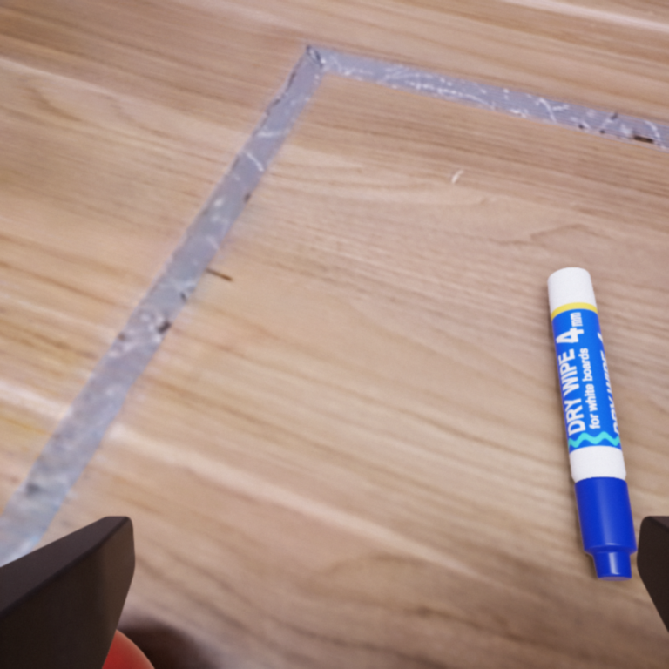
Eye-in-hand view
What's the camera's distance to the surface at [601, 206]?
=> Depth: 11.7 inches.
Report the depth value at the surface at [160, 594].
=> 8.2 inches.
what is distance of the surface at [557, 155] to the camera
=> The camera is 12.4 inches from the surface at [557, 155].
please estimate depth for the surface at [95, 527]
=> 3.7 inches or so.
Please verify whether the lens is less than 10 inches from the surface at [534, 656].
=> yes
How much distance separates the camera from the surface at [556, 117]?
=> It's about 13.0 inches away.
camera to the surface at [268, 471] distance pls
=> 9.1 inches, roughly.
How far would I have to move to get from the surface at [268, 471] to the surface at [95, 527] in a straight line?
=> Around 5.4 inches.
